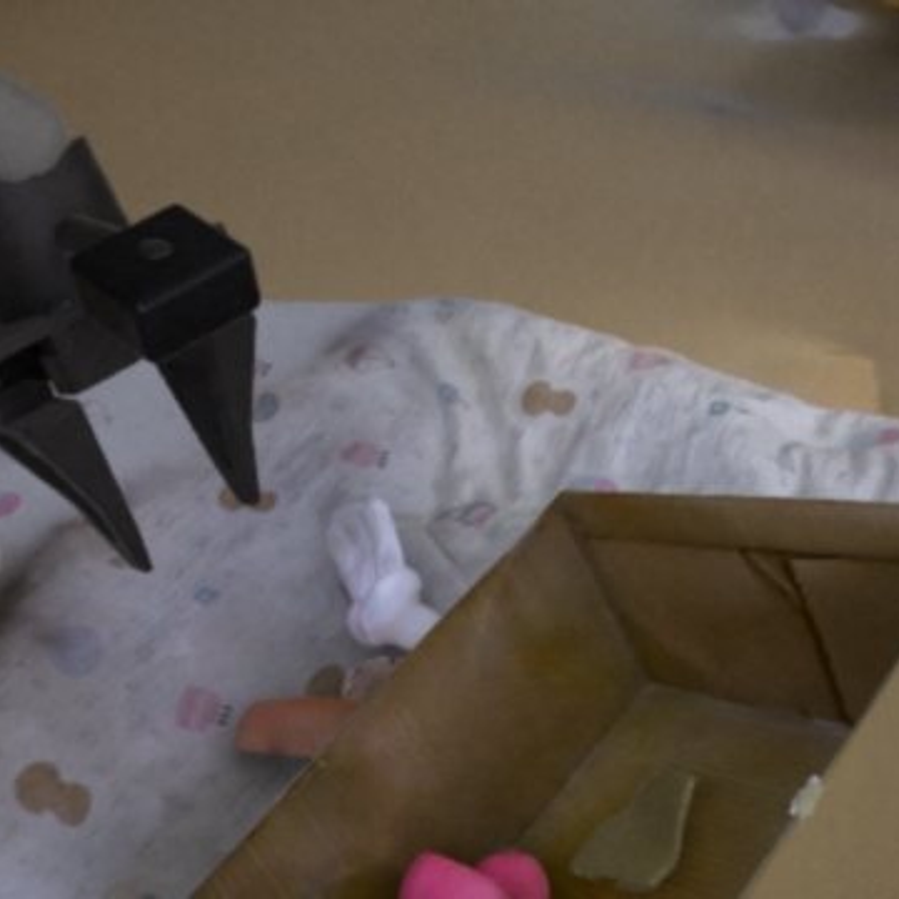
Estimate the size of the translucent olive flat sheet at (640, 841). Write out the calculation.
Actual size ≈ 4.6 cm
Edges: (609, 877), (695, 779)
Size in pixels = √((695 - 609)² + (877 - 779)²) = 130 px
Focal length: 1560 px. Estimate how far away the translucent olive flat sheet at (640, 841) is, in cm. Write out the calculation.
Depth = focal length × actual size / size in pixels = 1560 × 4.6 / 130 = 55.2 cm
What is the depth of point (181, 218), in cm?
47.9
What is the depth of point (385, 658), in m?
0.65
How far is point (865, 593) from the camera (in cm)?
52.5
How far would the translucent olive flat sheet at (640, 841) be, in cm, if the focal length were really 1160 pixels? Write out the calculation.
Depth = focal length × actual size / size in pixels = 1160 × 4.6 / 130 = 41.0 cm
